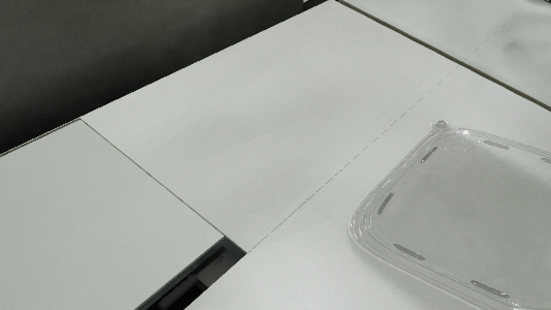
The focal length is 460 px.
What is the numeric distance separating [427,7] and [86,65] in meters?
0.409

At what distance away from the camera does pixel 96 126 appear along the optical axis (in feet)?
1.165

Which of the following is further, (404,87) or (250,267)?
(404,87)

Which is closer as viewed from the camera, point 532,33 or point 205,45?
point 205,45

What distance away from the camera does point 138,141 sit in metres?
0.350

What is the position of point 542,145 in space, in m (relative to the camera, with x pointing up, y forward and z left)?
(0.009, 0.406, -0.243)

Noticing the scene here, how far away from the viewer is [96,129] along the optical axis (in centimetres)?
35.3

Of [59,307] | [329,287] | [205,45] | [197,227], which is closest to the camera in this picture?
[59,307]

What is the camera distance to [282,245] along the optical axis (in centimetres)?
29.7

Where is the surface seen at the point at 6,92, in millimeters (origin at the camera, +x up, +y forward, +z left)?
(44, 342, 190)

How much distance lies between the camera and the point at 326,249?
299mm

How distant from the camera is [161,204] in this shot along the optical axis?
0.310m

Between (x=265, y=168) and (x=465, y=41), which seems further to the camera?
(x=465, y=41)

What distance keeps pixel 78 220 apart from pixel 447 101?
333 millimetres

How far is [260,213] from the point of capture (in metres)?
0.314

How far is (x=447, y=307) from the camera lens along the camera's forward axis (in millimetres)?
278

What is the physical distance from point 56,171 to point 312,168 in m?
0.177

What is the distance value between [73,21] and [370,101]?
24.9 cm

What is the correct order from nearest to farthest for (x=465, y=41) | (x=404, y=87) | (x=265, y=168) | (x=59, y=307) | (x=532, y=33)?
(x=59, y=307)
(x=265, y=168)
(x=404, y=87)
(x=465, y=41)
(x=532, y=33)

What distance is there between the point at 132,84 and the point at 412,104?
0.257 metres

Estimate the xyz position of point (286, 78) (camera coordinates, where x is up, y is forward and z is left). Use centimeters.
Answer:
(7.1, 43.0, -1.1)

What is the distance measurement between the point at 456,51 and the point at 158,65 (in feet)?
1.047

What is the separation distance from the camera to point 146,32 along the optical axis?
411 millimetres
